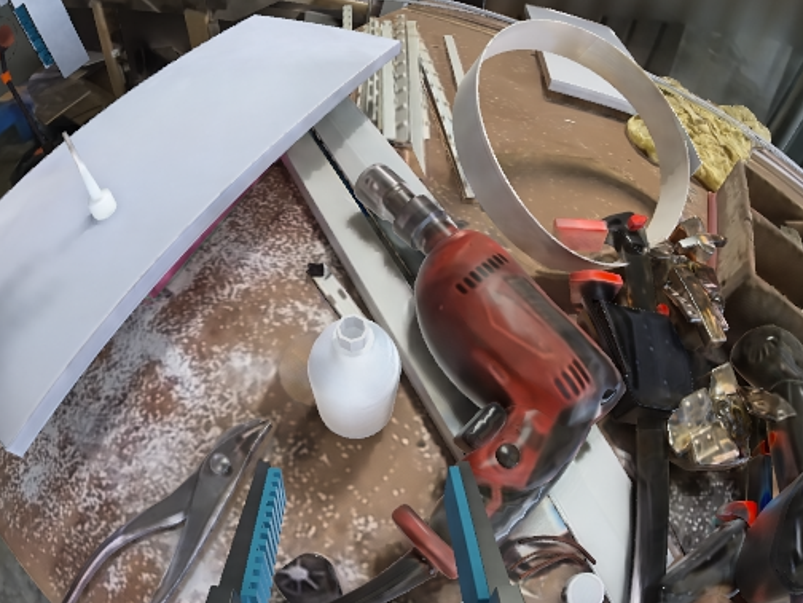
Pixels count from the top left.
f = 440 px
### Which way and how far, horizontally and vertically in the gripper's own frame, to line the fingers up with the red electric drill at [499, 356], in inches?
3.0 to the right, 0.6 down

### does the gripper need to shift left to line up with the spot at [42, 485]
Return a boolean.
true

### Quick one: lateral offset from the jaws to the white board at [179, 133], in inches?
5.8 to the left

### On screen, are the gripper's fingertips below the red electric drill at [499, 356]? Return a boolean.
true

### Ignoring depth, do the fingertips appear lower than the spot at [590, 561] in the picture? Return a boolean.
false

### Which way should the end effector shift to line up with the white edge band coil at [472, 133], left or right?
right

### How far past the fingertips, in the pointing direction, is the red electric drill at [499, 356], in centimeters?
10.6

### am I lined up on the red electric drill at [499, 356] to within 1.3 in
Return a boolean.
false

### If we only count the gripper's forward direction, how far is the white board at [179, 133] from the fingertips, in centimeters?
24.5

